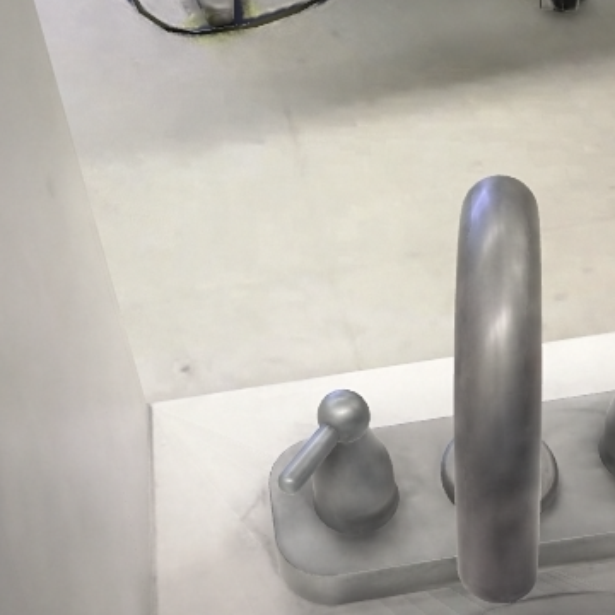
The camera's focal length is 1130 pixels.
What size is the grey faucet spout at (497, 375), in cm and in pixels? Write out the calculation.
Real size ≈ 10.1 cm
Opposite edges: (497, 174), (497, 603)
Apparent size = 603 − 174 = 429 px
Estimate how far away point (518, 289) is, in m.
0.247
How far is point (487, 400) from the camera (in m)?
0.242
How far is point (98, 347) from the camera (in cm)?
35.4
